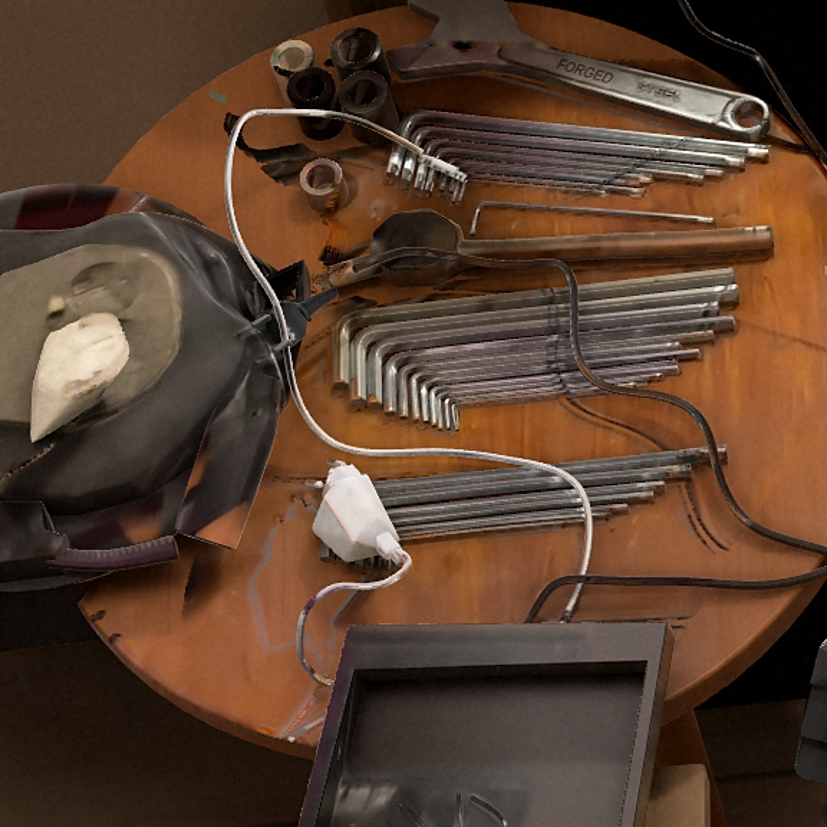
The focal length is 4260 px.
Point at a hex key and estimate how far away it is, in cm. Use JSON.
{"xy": [451, 132], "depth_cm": 251.2}
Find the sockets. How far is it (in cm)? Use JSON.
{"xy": [363, 92], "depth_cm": 251.9}
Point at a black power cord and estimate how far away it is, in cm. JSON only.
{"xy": [596, 580], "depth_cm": 233.9}
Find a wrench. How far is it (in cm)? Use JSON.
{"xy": [491, 33], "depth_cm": 253.8}
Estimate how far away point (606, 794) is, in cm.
226.8
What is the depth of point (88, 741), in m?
2.79
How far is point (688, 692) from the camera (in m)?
2.32
